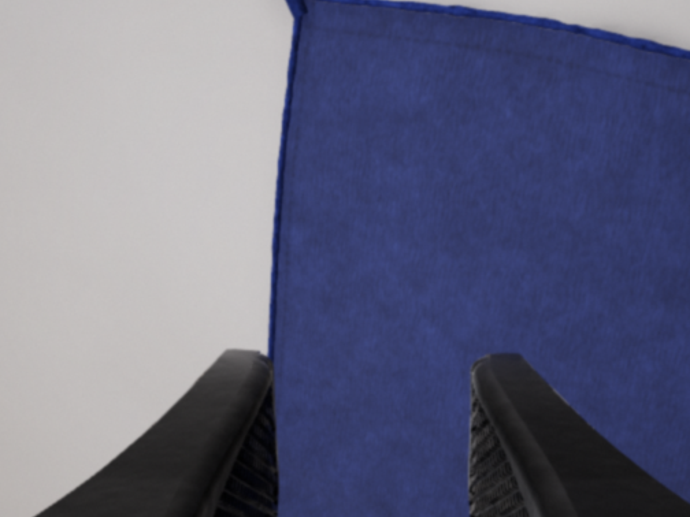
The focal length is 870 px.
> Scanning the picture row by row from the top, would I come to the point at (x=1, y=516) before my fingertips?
No
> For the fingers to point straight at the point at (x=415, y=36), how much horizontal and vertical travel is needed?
Right 0.4 inches; up 1.1 inches
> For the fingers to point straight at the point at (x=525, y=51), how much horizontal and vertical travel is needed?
Right 1.5 inches; up 1.0 inches
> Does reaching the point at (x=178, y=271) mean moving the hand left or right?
Left
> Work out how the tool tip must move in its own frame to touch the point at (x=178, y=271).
Left 2.7 inches; down 2.2 inches; forward 6.9 inches
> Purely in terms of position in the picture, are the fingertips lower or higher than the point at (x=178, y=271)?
Lower
